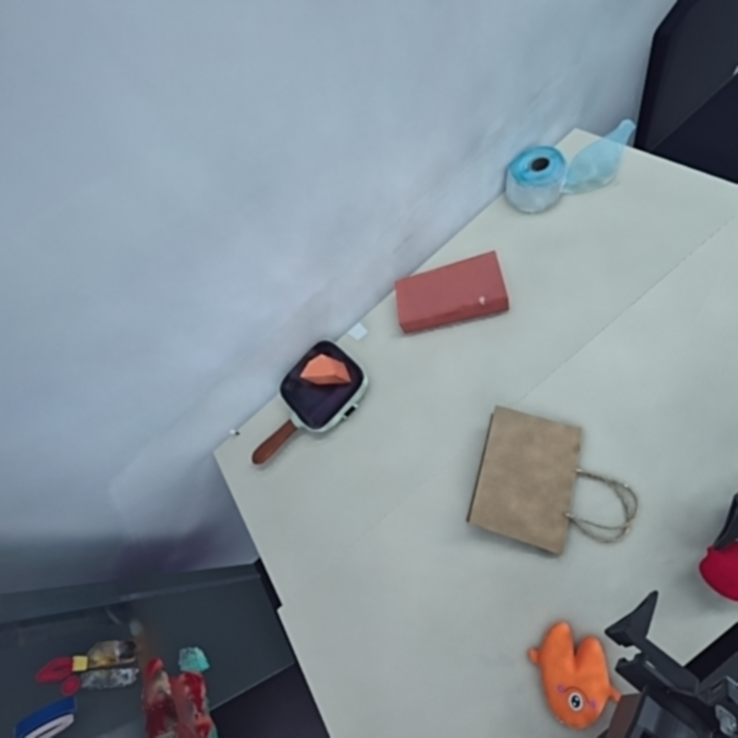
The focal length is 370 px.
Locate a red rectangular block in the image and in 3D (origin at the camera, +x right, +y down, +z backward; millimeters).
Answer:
(469, 287), at (212, -172, -777)

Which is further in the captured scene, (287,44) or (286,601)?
(286,601)

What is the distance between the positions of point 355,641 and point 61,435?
2.115ft

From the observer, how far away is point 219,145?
0.50m

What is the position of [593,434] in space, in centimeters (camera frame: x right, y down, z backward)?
(38.8, 11.4, -63.7)

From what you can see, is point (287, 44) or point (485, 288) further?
point (485, 288)

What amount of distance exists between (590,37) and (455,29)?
14.68 inches

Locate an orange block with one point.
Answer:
(336, 372)

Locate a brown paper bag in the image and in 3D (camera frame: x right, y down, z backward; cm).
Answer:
(522, 461), at (25.7, 15.5, -61.6)

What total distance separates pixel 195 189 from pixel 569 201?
76.7cm

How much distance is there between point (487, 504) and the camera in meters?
0.60

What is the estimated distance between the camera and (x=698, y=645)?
499 mm

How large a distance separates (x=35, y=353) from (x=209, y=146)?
0.40m

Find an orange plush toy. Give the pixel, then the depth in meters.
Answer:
[565, 687], 0.499 meters

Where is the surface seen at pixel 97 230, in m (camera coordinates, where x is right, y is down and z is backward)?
(-0.361, -0.185, -0.490)

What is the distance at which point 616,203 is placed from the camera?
781 millimetres

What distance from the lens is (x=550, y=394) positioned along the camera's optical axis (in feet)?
2.26

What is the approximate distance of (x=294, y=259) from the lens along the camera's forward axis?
695 mm

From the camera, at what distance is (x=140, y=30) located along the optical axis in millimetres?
393

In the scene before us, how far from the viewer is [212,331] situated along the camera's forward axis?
2.290 ft

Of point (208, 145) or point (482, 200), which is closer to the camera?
point (208, 145)

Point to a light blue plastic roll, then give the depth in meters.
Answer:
(533, 181), 0.804 meters
